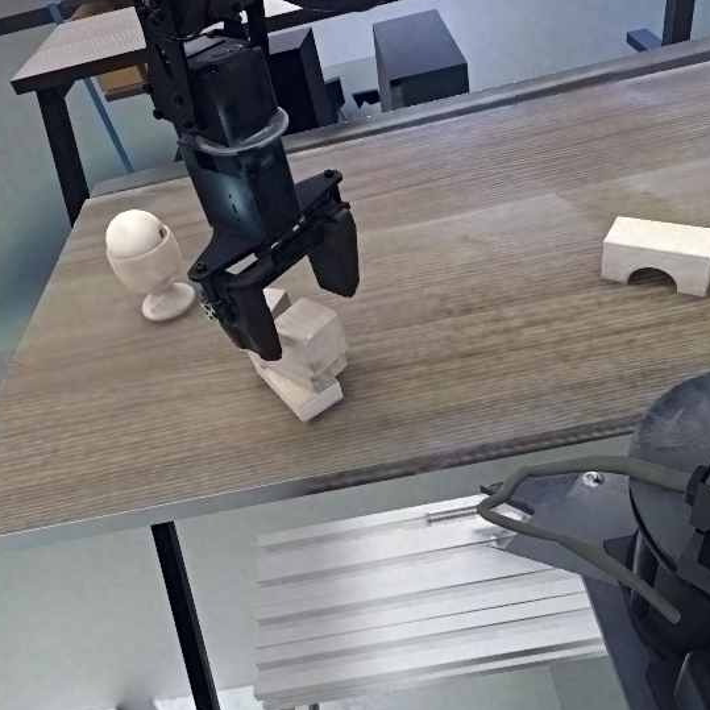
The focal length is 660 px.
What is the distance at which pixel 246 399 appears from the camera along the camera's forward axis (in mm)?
418

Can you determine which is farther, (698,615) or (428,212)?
(428,212)

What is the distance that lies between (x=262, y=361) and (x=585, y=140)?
0.356 meters

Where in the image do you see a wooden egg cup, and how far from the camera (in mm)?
(142, 278), 468 mm

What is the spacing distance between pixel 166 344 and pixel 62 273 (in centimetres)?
17.2

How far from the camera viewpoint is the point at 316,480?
36.6cm

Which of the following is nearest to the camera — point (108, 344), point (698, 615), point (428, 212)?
point (698, 615)

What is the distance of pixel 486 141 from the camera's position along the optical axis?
1.974ft

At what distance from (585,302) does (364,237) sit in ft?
0.610

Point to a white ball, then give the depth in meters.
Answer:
(138, 232), 0.455 meters

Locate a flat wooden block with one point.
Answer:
(303, 398)

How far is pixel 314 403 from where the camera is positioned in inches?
15.32

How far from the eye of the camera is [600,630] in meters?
0.267

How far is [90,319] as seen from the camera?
521 millimetres

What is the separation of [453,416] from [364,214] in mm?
241

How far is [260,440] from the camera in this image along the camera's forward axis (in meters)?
0.391

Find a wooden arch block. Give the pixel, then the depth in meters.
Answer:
[652,246], 0.399 meters

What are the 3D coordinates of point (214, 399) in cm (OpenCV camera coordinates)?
(-9.0, 2.9, 42.4)

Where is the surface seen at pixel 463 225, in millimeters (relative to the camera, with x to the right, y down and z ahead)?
(84, -100, 511)

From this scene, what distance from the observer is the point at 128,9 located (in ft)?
2.264

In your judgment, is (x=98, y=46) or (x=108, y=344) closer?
(x=108, y=344)
